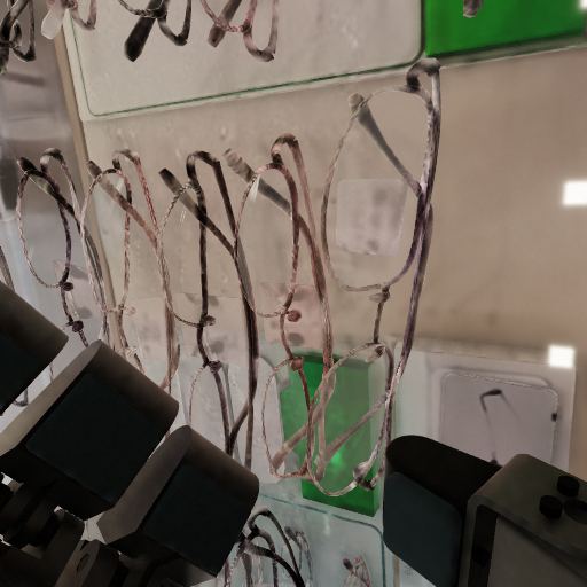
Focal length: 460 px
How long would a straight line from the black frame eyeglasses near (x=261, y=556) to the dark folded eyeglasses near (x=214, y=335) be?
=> That's roughly 10.4cm.
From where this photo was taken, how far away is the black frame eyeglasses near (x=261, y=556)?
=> About 20.9cm.
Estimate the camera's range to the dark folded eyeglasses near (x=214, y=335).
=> Looks like 19.6cm.
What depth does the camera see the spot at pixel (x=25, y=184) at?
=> I'd say 18.1cm.
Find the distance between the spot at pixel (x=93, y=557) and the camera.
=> The camera is 10.1cm from the spot at pixel (x=93, y=557).
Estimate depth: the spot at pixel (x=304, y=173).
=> Maybe 15.2cm.
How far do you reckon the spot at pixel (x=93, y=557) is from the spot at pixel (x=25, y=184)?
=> Roughly 14.2cm.
